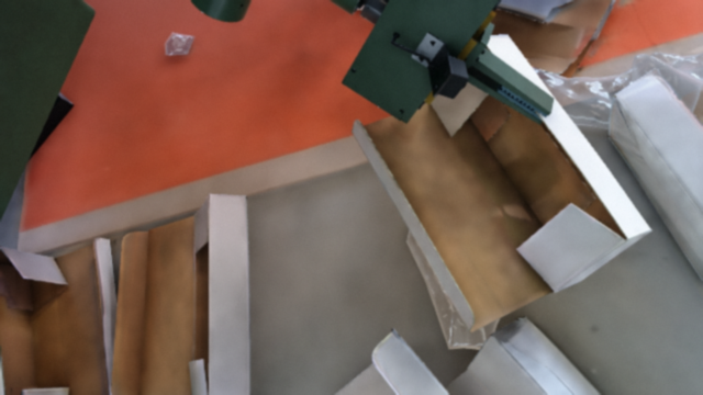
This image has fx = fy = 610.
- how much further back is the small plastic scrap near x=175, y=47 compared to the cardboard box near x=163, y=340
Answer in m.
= 0.122
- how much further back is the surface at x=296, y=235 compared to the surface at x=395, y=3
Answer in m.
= 0.236
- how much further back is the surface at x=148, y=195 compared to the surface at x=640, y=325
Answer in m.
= 0.205
